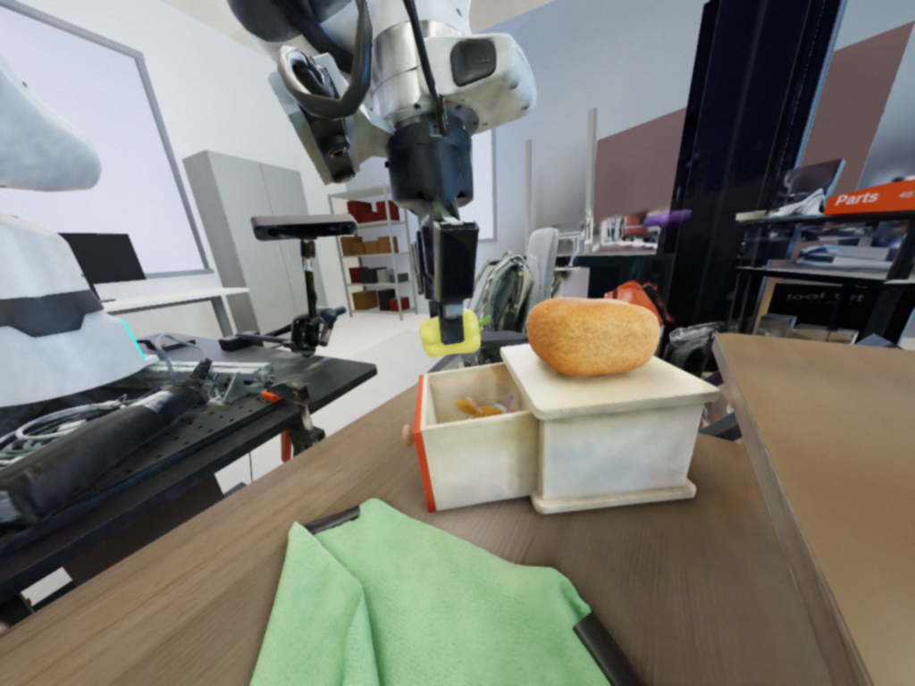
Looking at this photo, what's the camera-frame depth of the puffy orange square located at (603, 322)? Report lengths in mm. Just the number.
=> 229
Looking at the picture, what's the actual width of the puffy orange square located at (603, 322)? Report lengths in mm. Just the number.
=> 71
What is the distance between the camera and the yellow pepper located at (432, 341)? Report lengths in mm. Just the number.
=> 264
